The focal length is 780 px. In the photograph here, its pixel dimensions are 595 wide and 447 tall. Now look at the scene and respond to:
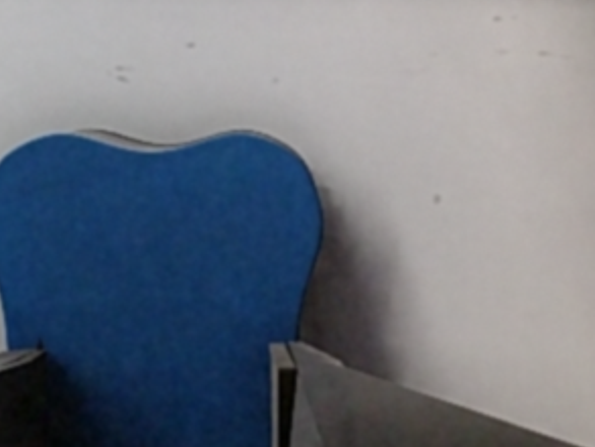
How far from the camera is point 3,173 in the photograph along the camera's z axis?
87mm

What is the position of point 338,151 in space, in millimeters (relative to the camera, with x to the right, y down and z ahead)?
(5, -10, 107)

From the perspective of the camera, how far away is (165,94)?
0.10 metres

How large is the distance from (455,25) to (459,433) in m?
0.07

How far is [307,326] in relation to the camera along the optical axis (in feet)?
0.35

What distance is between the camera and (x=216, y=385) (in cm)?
8.9

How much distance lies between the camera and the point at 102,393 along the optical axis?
0.09 m

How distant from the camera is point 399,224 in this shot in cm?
10.8

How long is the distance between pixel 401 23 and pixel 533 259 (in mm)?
37

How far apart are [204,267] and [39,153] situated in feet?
0.07

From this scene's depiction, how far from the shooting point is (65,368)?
0.09 m

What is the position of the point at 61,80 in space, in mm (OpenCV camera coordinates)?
(-32, -19, 104)

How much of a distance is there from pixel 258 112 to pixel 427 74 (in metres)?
0.02

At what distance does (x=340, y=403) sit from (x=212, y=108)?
60mm

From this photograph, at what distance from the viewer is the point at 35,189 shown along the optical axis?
0.286ft

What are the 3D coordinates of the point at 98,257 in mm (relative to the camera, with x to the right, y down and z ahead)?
(-23, 4, 88)

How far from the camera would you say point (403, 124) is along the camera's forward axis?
108 millimetres
